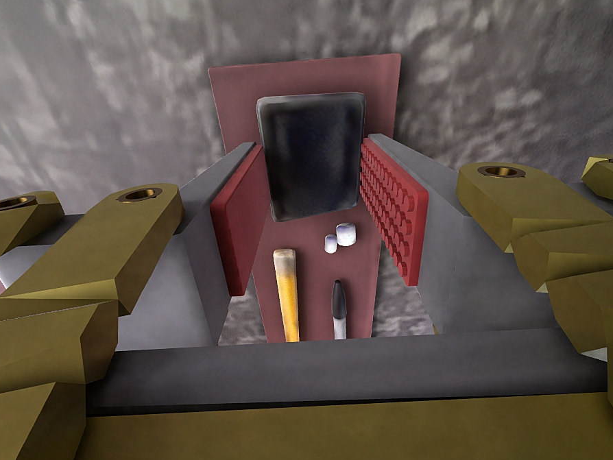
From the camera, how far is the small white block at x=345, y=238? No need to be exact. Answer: 14 cm
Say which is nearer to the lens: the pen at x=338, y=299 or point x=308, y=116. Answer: Point x=308, y=116
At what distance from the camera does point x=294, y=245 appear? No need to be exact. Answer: 15 cm
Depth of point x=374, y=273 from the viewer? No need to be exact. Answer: 16 cm
